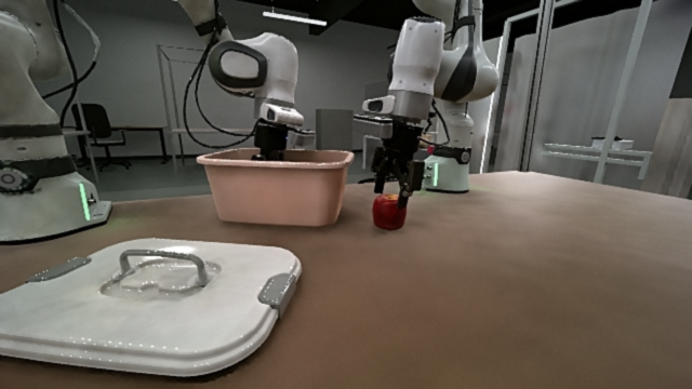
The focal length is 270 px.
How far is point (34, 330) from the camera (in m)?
0.261
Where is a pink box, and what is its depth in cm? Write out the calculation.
Pixel: (303, 200)
Opposite edges: (209, 185), (343, 189)
Apparent size = √((343 - 209)² + (189 - 185)²) = 134 px
Real size ≈ 28.2 cm
Depth = focal length · real size / apparent size = 270 · 28.2 / 134 = 56.8 cm
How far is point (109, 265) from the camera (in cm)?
38.6
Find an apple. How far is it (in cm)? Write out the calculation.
Pixel: (397, 218)
Opposite edges: (389, 194), (389, 230)
Apparent size = 230 - 194 = 36 px
Real size ≈ 8.1 cm
Depth = focal length · real size / apparent size = 270 · 8.1 / 36 = 60.8 cm
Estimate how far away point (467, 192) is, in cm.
91.3
